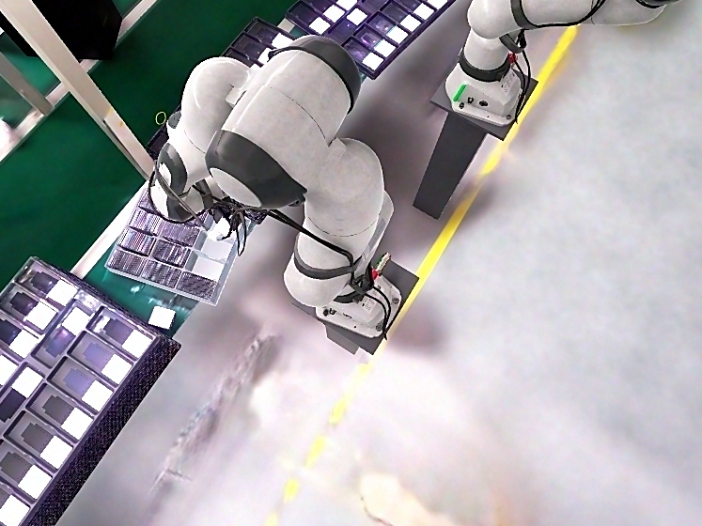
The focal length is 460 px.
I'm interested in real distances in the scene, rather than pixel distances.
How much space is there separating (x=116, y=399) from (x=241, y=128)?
78.5 centimetres

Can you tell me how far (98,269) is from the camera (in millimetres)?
1213

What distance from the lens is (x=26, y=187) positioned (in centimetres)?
129.8

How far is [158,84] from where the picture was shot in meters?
1.410

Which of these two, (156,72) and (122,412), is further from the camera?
(156,72)

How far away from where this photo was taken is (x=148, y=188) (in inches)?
32.18

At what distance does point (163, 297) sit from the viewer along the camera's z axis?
3.929 ft

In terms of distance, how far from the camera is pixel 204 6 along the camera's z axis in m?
1.502

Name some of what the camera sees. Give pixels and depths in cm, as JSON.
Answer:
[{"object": "translucent compartment tray", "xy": [208, 253], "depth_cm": 123.3}]

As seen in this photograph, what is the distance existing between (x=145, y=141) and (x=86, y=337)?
624 millimetres

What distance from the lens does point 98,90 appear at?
931 mm

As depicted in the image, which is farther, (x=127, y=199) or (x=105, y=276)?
(x=127, y=199)

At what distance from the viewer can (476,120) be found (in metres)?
1.299

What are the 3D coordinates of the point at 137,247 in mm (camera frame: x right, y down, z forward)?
(-556, -40, 1183)

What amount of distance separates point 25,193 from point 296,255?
40.03 inches

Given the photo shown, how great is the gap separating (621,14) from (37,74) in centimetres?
159.2

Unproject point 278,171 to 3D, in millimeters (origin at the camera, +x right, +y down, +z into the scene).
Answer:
(-77, -96, 481)

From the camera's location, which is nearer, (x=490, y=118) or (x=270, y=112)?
(x=270, y=112)
